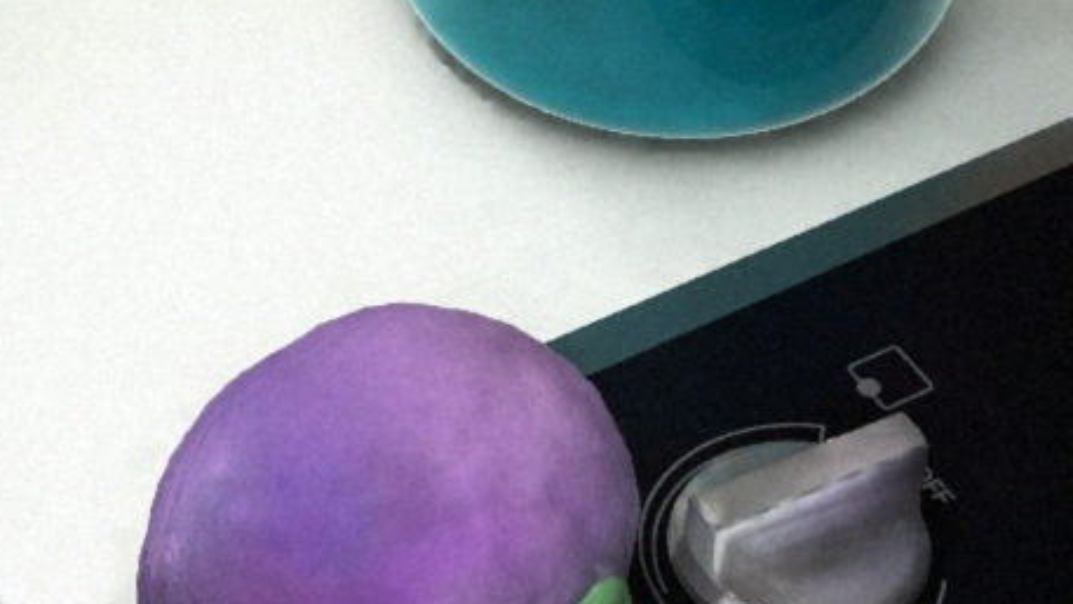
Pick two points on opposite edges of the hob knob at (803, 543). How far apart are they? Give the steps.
True span ~ 4.1 cm
Edges: (674, 572), (922, 517)
Span in the image = sqrt((922 - 674)**2 + (572 - 517)**2) = 254 px
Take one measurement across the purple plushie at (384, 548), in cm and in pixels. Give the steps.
True span ~ 7.1 cm
Edges: (148, 525), (628, 572)
Span in the image = sqrt((628 - 148)**2 + (572 - 525)**2) = 482 px
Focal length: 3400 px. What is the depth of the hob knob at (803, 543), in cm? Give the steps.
Depth = focal length * true span / span in the image = 3400 * 4.1 / 254 = 54.9 cm
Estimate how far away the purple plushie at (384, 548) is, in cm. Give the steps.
Depth = focal length * true span / span in the image = 3400 * 7.1 / 482 = 50.1 cm
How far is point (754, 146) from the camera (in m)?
0.62
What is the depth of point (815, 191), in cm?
61.1
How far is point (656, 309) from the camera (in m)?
0.58
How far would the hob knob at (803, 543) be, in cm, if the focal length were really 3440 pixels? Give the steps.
Depth = focal length * true span / span in the image = 3440 * 4.1 / 254 = 55.5 cm
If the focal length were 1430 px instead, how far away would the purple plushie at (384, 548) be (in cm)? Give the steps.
Depth = focal length * true span / span in the image = 1430 * 7.1 / 482 = 21.1 cm
